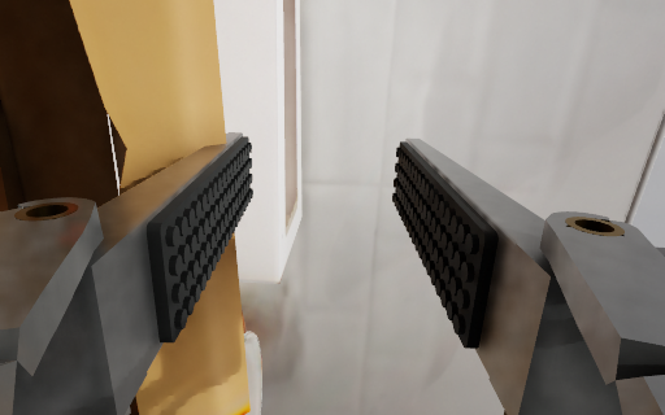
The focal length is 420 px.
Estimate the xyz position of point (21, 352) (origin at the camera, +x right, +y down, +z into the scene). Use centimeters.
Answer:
(-2.0, 0.9, 2.7)

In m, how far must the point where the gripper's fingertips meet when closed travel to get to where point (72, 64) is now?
0.14

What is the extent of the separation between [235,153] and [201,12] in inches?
1.33

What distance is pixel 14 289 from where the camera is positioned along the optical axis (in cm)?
3.1

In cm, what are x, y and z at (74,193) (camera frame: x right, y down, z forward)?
(-12.8, -0.7, 20.8)

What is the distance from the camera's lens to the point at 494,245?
0.06 meters

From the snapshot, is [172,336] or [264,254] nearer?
[172,336]

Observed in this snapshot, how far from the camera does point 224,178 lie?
91 mm

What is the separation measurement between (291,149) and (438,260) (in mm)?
325

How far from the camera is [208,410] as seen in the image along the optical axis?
12.7cm

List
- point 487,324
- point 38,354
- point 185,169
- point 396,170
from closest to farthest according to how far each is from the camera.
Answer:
point 38,354 → point 487,324 → point 185,169 → point 396,170

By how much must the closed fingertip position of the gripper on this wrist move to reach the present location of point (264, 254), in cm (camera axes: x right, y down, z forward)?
(-4.7, 4.6, 17.5)

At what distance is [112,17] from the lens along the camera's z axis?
8.5cm

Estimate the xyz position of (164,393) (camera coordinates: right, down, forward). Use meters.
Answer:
(-0.046, 0.051, 0.115)

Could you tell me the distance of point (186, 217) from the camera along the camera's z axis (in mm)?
68

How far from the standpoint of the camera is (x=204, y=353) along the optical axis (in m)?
0.12

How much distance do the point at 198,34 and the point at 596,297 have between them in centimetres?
9.6

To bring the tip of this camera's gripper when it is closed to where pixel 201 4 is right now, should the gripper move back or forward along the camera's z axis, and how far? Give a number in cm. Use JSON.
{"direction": "back", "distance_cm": 3.4}

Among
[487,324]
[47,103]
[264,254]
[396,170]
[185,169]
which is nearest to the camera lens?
[487,324]

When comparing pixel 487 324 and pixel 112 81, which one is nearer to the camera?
pixel 487 324

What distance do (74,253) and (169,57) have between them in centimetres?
6.9

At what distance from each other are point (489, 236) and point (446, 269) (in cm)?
1.6

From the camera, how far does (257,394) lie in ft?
1.50

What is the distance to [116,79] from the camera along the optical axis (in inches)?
3.46

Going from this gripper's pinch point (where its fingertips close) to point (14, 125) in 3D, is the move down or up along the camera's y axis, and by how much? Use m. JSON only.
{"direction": "up", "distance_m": 0.027}
